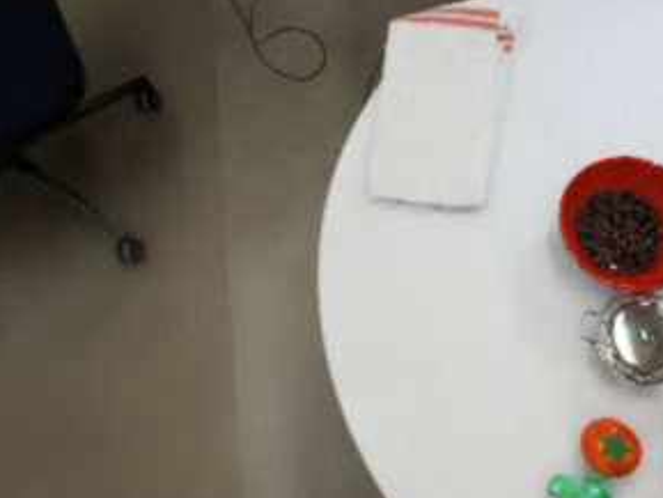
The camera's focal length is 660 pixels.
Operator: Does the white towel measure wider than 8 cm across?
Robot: yes
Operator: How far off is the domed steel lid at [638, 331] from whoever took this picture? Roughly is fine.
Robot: 71 cm
